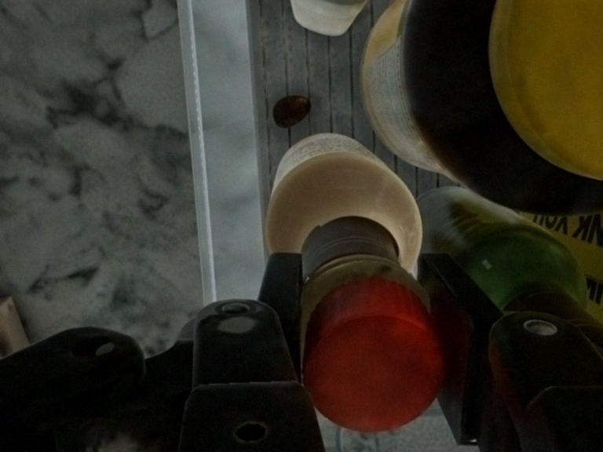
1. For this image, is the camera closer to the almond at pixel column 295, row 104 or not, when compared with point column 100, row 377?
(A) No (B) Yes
(A)
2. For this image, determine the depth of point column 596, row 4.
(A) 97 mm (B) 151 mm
(A)
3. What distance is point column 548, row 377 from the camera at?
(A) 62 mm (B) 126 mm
(A)
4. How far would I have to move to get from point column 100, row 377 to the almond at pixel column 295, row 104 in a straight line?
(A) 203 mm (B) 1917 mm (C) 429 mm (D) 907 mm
(A)
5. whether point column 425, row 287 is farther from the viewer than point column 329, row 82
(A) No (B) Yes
(A)
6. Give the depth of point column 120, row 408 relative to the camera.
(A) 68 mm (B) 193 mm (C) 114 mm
(A)
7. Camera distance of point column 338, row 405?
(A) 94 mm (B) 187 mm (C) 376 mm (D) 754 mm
(A)
